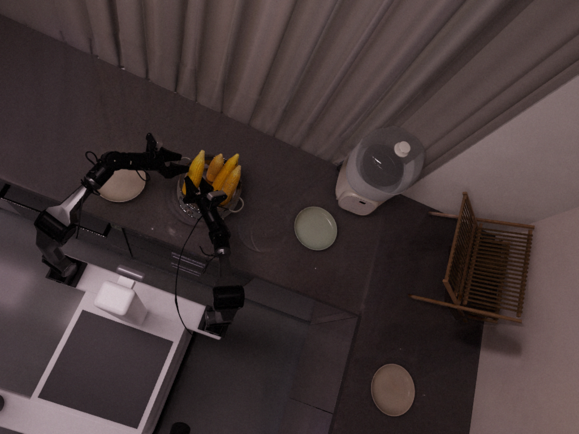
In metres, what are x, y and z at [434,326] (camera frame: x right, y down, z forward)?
(0.651, 0.491, 1.850)

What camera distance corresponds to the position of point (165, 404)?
2034 mm

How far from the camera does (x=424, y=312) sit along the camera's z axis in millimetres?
1857

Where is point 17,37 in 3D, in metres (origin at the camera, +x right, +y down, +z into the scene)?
(-1.126, -0.747, 1.708)

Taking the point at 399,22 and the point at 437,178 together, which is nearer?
the point at 399,22

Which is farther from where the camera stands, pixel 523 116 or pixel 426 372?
pixel 426 372

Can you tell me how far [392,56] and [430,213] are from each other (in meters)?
0.94

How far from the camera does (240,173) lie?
1.60 meters

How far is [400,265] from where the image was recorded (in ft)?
6.21

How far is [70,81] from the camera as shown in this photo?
1715 millimetres

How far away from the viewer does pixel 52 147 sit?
1.61 metres

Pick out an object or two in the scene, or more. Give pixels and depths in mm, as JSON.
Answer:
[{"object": "light green plate", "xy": [316, 221], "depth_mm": 1837}, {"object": "kitchen appliance", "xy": [371, 159], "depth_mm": 1579}, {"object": "yellow corn", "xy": [198, 164], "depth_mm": 1421}, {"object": "dish rack", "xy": [482, 277], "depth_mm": 1760}, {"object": "beige plate", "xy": [391, 391], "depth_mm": 1700}]

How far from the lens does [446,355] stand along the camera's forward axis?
71.81 inches

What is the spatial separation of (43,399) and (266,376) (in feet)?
4.03

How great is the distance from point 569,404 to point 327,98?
135.8cm

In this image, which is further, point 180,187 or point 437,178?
point 437,178

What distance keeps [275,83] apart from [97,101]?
763mm

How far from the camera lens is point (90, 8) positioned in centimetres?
152.5
